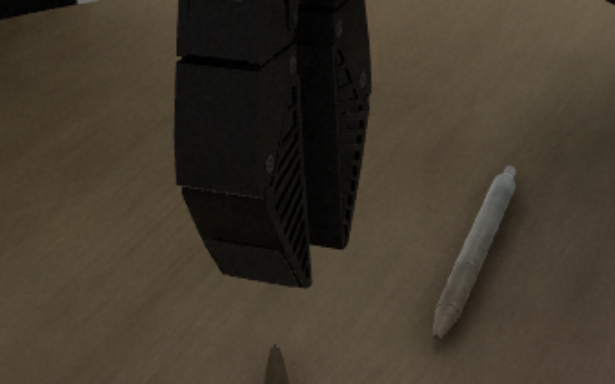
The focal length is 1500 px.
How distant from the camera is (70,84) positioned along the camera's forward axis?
74.3cm

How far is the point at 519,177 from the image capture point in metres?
0.630

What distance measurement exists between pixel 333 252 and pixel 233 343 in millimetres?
74

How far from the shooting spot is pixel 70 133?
2.251ft

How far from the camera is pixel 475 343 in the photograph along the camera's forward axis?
512 mm

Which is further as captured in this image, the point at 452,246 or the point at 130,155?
the point at 130,155

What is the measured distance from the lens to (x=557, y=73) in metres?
0.735

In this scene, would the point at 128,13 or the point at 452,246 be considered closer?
the point at 452,246

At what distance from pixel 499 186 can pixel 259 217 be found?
215 mm

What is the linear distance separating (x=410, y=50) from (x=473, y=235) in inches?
8.90

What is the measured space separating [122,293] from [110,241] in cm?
4.4

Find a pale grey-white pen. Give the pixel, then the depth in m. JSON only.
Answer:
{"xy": [497, 190], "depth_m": 0.598}

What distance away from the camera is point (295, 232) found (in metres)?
0.420

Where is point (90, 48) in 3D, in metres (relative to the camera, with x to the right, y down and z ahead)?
(-0.116, -0.077, 0.791)

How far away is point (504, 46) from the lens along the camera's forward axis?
0.772m

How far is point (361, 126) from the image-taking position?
18.10 inches

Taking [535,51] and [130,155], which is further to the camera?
[535,51]

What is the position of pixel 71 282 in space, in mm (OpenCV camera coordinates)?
(-88, 34, 557)
